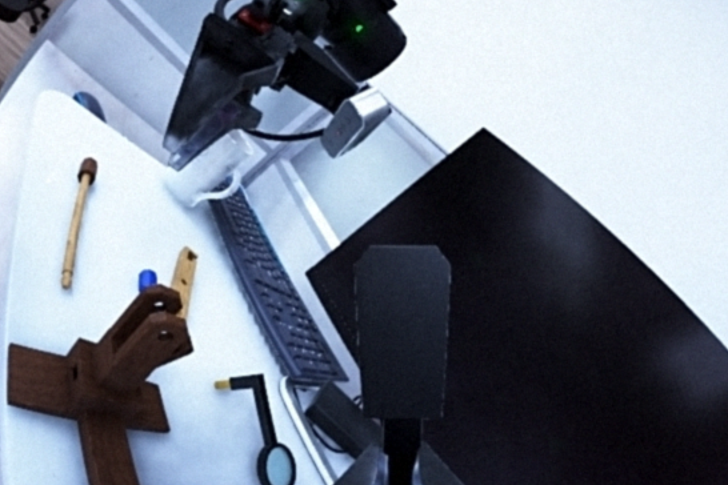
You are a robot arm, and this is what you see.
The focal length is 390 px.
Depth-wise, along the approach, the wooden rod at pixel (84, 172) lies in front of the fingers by 237 millimeters.
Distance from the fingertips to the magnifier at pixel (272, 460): 270 millimeters.
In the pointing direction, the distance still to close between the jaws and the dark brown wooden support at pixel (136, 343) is 84 millimeters.
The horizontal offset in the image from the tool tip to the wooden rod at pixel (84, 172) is 325 millimeters left.
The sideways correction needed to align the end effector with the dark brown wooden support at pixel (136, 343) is 135 millimeters left.
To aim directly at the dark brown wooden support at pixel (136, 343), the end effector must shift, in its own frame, down.
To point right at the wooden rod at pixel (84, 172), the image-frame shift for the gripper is up.
